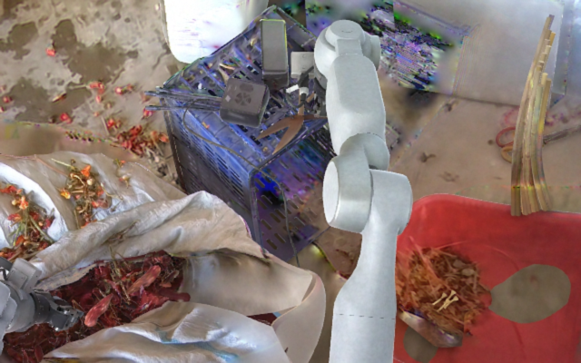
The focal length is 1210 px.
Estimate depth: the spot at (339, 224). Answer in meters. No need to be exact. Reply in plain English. Roughly 1.7m from the viewpoint.
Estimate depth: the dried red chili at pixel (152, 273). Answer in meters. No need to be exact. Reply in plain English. Roughly 2.2m from the viewpoint.
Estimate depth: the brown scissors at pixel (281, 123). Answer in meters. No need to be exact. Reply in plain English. Roughly 2.3m from the viewpoint.
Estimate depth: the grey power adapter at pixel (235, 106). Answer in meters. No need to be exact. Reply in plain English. Roughly 2.3m from the viewpoint.
